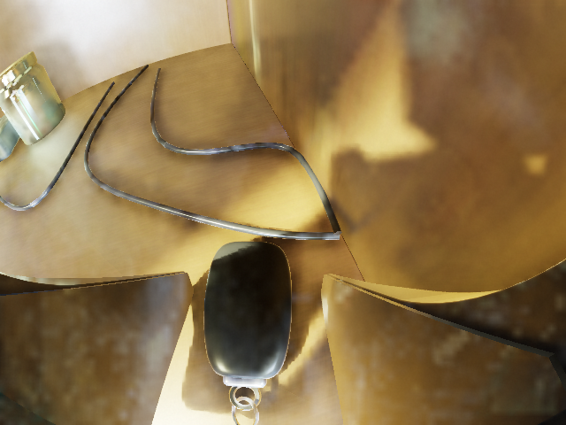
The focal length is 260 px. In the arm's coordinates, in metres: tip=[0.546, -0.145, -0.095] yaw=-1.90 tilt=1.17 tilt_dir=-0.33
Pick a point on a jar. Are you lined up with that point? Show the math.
Jar: at (27, 107)
Where the gripper would land if it went straight down: (255, 286)
Error right in the picture ≈ -0.224 m
Error up in the picture ≈ 0.129 m
Picture right, in the arm's axes = (cos(yaw), sin(yaw)) = (cos(-1.90), sin(-1.90)) = (-0.323, -0.946)
Picture up, in the arm's axes = (-sin(yaw), cos(yaw)) = (0.946, -0.323)
Move = error right × picture right + error up × picture up = -0.224 × (-0.323, -0.946) + 0.129 × (0.946, -0.323) = (0.194, 0.170) m
Goal = tip + move = (0.546, -0.145) + (0.194, 0.170) = (0.740, 0.025) m
Length of the move = √(0.194² + 0.170²) = 0.258 m
Lined up (within 0.02 m)? 0.258 ≥ 0.02, so no
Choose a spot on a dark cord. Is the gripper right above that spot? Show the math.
Dark cord: at (66, 161)
Where the gripper would land if it went straight down: (255, 286)
Error right in the picture ≈ -0.153 m
Error up in the picture ≈ 0.083 m
Picture right, in the arm's axes = (cos(yaw), sin(yaw)) = (cos(-1.90), sin(-1.90)) = (-0.323, -0.946)
Picture up, in the arm's axes = (-sin(yaw), cos(yaw)) = (0.946, -0.323)
Move = error right × picture right + error up × picture up = -0.153 × (-0.323, -0.946) + 0.083 × (0.946, -0.323) = (0.128, 0.118) m
Goal = tip + move = (0.546, -0.145) + (0.128, 0.118) = (0.674, -0.027) m
Length of the move = √(0.128² + 0.118²) = 0.174 m
Lined up (within 0.02 m)? 0.174 ≥ 0.02, so no
